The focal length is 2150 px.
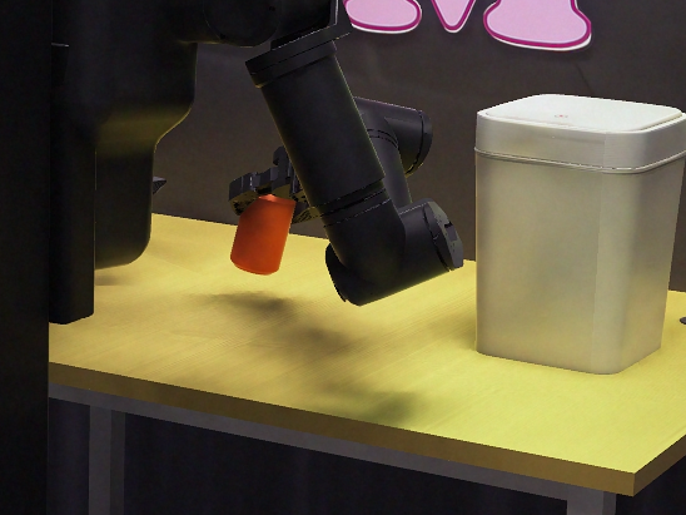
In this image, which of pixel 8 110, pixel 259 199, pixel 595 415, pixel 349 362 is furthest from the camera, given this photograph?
pixel 259 199

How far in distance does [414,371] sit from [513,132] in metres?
0.305

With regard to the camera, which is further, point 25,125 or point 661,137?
point 661,137

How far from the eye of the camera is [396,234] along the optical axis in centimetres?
222.0

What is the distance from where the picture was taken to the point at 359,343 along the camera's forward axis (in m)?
2.648

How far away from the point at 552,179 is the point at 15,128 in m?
0.695

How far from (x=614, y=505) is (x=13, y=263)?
2.258ft

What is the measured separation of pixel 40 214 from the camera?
7.156 ft

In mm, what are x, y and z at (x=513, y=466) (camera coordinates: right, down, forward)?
(179, 219, 2255)

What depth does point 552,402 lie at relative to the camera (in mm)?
2429

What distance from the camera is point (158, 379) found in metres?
2.462

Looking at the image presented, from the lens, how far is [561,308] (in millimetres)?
2554

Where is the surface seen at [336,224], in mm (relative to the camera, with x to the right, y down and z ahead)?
(-7, -33, 2206)

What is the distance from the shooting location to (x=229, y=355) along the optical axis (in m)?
2.574

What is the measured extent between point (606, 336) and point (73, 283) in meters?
0.675

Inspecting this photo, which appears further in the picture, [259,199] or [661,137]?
[259,199]

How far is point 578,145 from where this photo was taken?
8.194 feet
